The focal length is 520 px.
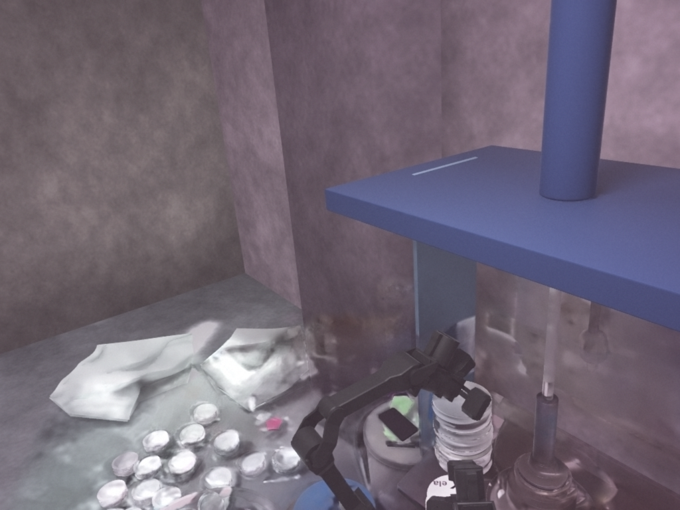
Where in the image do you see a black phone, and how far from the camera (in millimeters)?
(390, 420), 1882 millimeters

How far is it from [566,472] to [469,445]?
233mm

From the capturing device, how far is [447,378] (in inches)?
45.23

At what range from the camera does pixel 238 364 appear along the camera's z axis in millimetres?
2650

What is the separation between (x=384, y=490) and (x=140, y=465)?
115.6 cm

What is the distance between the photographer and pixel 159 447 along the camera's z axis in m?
2.410

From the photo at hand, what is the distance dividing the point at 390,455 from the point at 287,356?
3.589 feet

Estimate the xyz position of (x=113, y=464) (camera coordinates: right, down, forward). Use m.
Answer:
(-0.996, 0.923, 2.306)

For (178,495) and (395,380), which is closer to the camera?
(395,380)

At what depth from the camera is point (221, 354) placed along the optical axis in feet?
9.058

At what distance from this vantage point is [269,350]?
2.714m

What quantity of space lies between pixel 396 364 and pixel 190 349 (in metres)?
1.989

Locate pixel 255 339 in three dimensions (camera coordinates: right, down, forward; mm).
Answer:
(-422, 426, 2631)

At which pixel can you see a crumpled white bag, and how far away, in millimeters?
[115,376], 2623 millimeters

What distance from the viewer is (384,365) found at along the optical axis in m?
1.095

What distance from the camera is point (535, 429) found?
3.929 feet

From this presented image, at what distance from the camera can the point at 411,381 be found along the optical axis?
1070 mm

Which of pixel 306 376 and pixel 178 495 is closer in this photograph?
pixel 178 495

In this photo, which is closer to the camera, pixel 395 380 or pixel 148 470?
pixel 395 380
